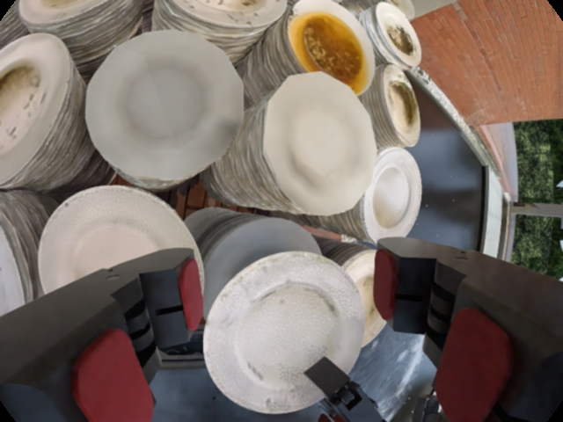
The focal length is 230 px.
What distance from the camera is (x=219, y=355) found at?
22.8 centimetres

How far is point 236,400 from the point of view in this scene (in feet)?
0.712

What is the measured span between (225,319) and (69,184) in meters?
0.408

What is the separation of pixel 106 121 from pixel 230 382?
0.360 meters

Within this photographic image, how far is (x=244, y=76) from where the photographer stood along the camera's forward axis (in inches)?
20.12

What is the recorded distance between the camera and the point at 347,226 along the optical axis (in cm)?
51.0

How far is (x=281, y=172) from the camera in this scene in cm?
31.2

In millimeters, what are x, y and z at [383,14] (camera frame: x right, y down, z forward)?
(294, -569, 462)

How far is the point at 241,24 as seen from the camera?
0.904 ft

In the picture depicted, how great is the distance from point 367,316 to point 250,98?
0.602 meters

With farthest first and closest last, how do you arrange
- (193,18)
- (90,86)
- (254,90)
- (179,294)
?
(254,90) → (193,18) → (90,86) → (179,294)

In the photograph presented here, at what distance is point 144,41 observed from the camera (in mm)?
231

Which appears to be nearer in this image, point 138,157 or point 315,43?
point 138,157

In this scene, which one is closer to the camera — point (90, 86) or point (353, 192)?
point (90, 86)

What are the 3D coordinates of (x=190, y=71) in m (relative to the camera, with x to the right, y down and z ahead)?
(-0.137, -0.209, 0.290)

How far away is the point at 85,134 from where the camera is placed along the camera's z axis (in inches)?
11.26

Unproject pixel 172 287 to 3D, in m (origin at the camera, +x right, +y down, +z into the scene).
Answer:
(-0.047, 0.033, 0.090)

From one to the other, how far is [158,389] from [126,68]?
550 millimetres

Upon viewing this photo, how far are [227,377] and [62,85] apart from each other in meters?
0.421

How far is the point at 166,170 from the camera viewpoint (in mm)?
275

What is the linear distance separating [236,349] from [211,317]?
0.053m

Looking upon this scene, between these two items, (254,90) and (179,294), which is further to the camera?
(254,90)

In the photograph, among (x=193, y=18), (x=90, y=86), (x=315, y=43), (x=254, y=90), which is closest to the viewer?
(x=90, y=86)
